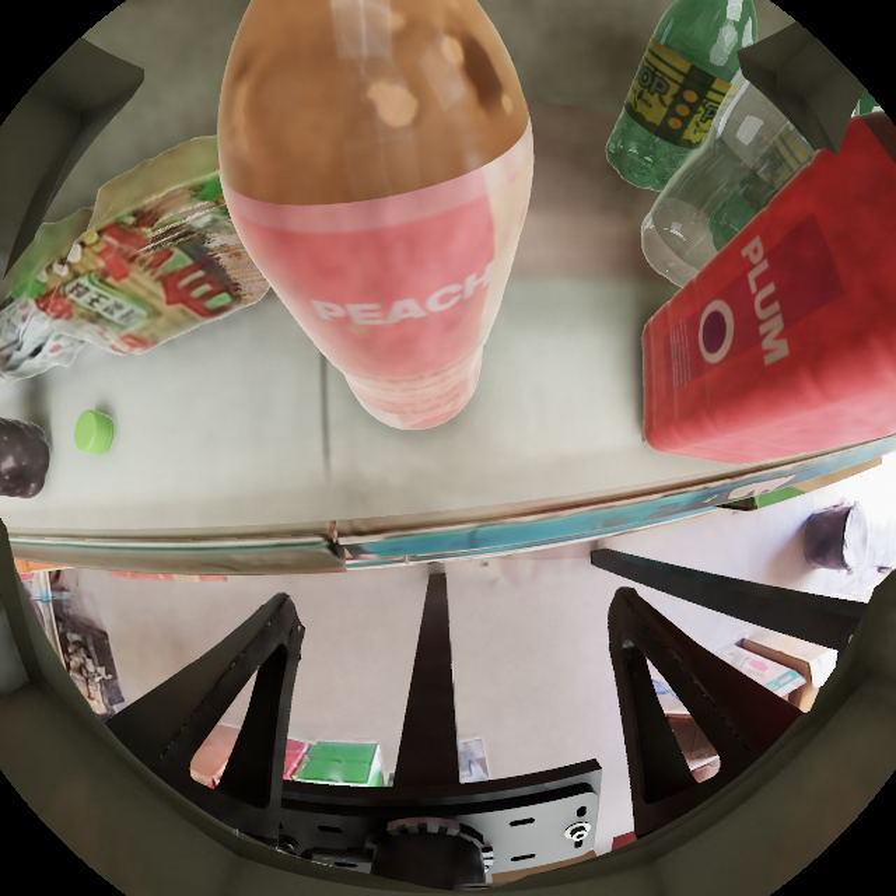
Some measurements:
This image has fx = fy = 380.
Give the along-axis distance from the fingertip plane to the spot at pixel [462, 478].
9.8 centimeters.
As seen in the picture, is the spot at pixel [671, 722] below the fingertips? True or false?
True.
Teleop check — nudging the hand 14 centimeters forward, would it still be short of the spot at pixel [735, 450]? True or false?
False.
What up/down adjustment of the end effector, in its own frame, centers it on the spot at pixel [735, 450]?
Up 1.1 centimeters.
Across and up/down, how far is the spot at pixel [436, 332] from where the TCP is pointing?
Left 0.4 centimeters and up 6.9 centimeters.
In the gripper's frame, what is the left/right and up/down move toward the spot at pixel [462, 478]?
Right 0.6 centimeters and down 2.1 centimeters.
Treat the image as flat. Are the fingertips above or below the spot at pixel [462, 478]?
Below.
